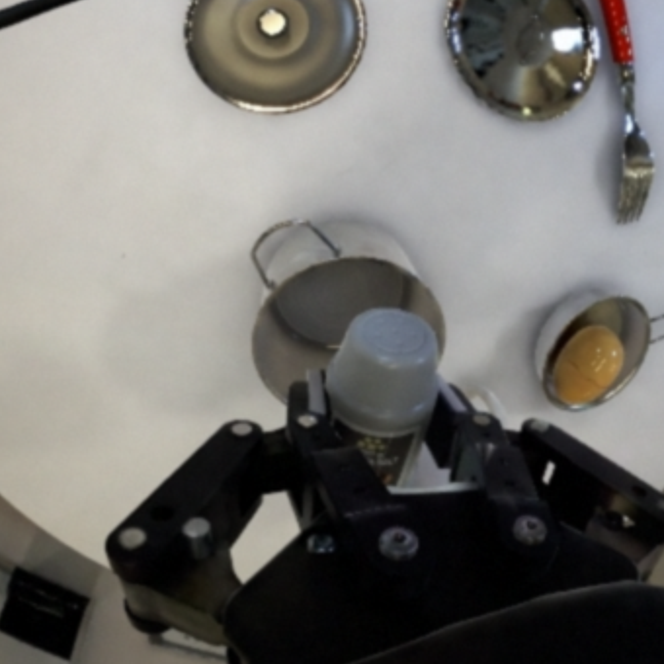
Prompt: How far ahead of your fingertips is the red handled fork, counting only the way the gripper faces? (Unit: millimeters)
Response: 53 millimetres

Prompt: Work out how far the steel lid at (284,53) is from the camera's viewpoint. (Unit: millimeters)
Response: 191 millimetres

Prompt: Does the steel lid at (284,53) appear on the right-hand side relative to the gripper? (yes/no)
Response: no

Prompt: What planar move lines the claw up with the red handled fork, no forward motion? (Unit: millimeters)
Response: right 153 millimetres, up 205 millimetres

